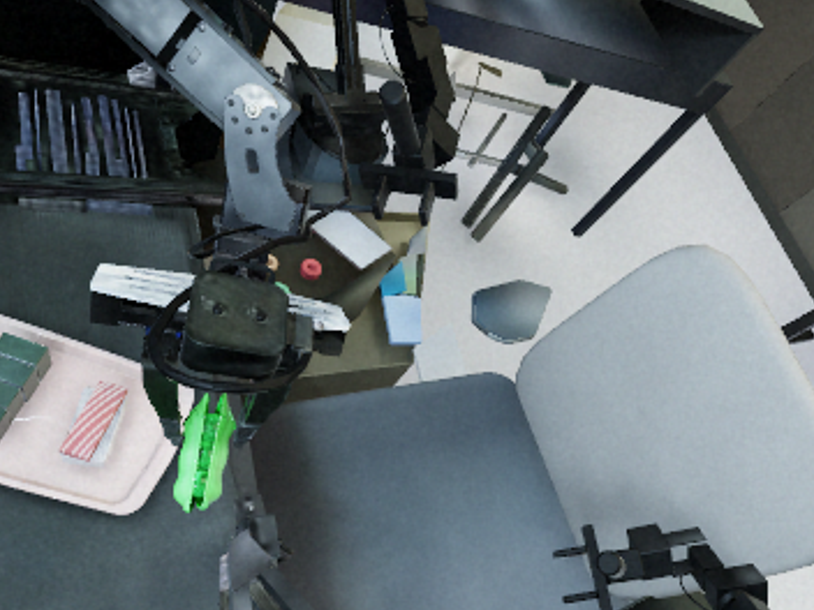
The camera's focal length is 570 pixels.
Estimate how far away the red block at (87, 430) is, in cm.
51.6
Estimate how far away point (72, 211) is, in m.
0.647
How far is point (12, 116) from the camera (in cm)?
66.4
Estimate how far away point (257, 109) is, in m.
0.311
